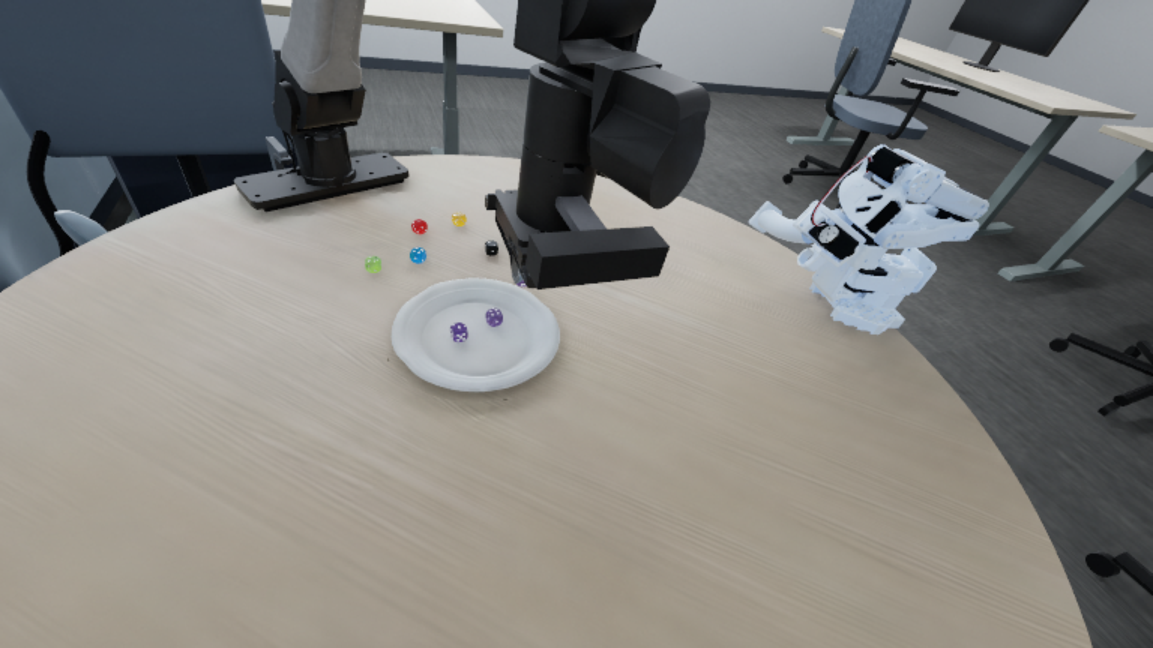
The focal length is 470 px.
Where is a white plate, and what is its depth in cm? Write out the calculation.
Pixel: (425, 354)
Edges: (392, 335), (559, 335)
Span in the image = 559 − 392 = 167 px
True span ≈ 15.5 cm
Distance from the camera = focal length × true span / span in the image = 470 × 15.5 / 167 = 43.6 cm
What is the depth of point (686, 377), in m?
0.472
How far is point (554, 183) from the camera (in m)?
0.333
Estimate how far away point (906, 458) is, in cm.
43.9
